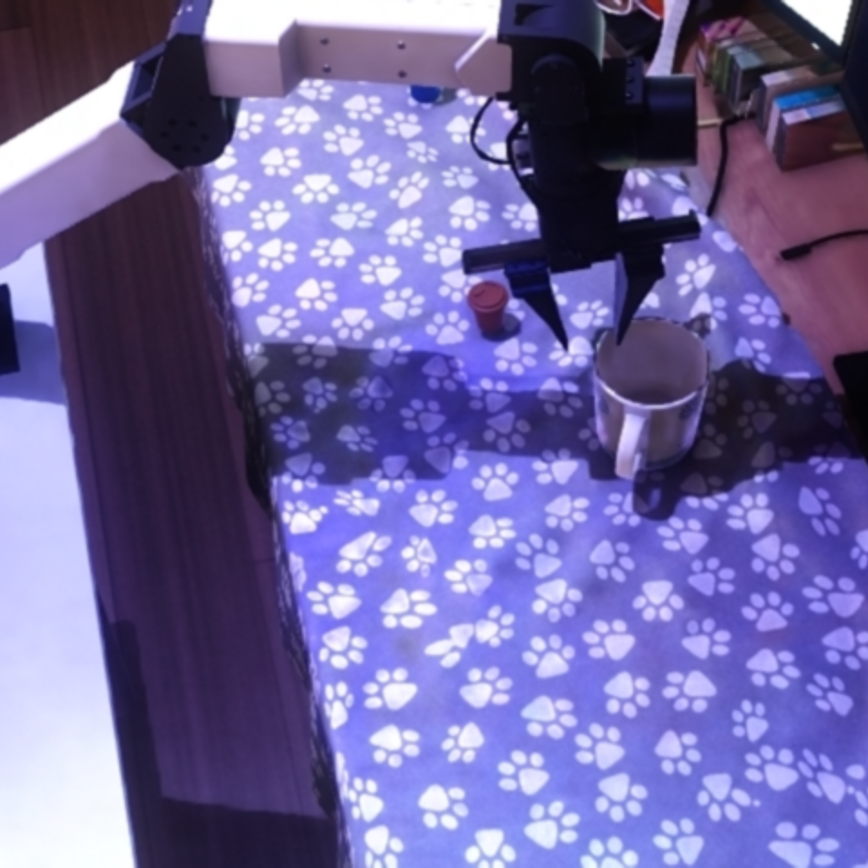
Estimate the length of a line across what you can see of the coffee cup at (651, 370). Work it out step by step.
Actual span ≈ 11.6 cm
Edges: (651, 316), (651, 468)
Apparent span = 468 - 316 = 152 px
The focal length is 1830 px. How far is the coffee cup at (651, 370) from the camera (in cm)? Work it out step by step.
Distance = focal length · actual span / apparent span = 1830 · 11.6 / 152 = 139.7 cm
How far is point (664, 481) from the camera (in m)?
1.406
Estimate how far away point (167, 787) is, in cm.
206.8
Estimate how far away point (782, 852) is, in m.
1.224
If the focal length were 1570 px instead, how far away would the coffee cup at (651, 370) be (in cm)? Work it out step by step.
Distance = focal length · actual span / apparent span = 1570 · 11.6 / 152 = 119.8 cm
